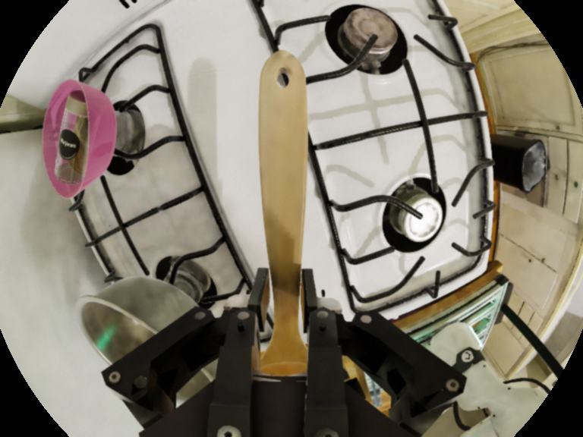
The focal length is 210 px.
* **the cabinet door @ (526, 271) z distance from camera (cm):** 89.0
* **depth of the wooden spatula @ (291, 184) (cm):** 10.9
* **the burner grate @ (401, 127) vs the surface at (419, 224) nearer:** burner grate @ (401, 127)
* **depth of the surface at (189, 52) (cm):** 15.7
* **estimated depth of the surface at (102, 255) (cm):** 23.8
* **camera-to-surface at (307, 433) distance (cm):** 3.5
